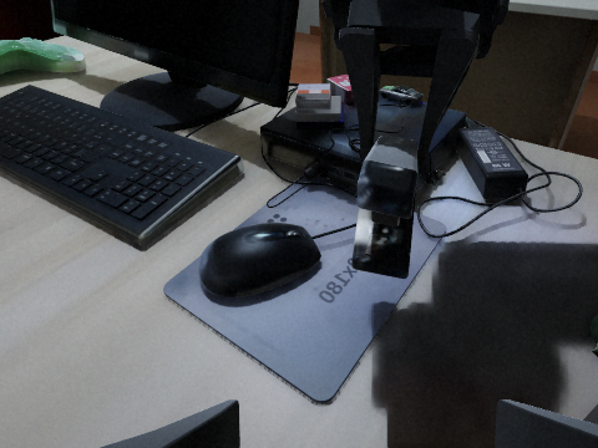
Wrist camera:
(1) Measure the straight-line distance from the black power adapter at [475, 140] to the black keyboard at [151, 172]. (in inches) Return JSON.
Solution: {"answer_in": 15}
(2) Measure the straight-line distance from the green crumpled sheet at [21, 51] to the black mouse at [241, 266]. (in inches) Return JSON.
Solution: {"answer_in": 27}
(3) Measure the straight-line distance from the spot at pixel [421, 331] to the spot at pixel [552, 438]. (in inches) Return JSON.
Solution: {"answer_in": 9}
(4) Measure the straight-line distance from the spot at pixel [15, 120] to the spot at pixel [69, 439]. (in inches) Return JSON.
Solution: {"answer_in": 20}
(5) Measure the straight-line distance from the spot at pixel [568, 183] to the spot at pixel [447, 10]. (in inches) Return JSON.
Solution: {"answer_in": 12}
